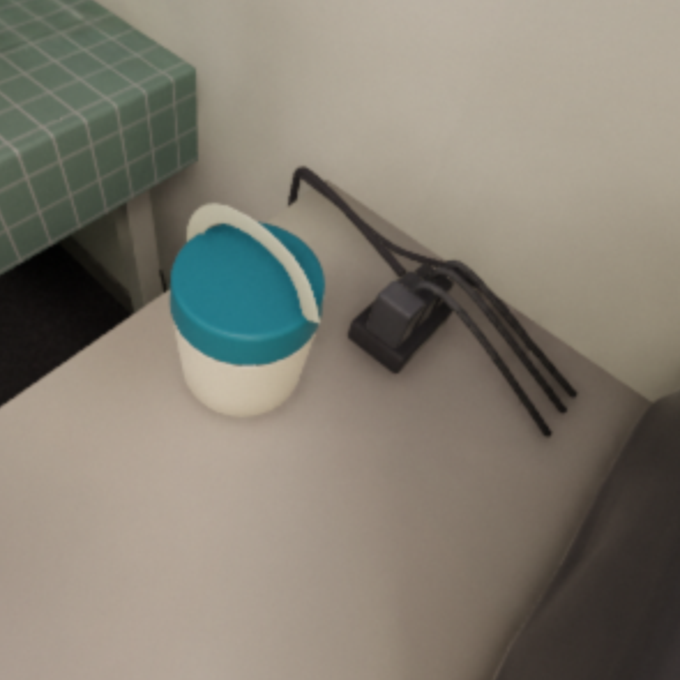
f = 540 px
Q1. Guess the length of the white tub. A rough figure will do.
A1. It measures roughly 14 cm.

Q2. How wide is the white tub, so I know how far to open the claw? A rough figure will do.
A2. My estimate is 10 cm.

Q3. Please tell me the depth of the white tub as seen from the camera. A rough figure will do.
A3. I'd estimate 33 cm.

